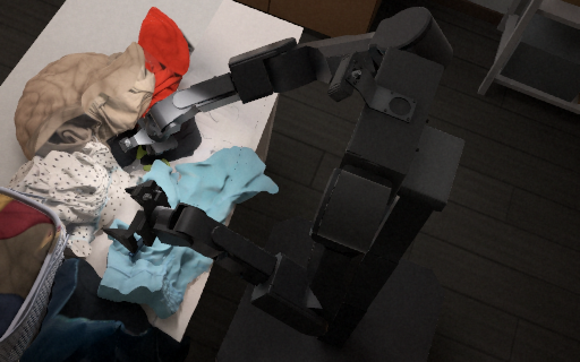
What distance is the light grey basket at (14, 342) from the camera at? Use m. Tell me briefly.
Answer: Roughly 1.46 m.
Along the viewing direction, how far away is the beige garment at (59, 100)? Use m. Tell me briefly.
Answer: I'd say 1.73 m.
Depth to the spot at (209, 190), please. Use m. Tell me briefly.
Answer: Roughly 1.83 m.
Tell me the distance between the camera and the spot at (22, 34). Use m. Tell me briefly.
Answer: Close to 2.91 m.
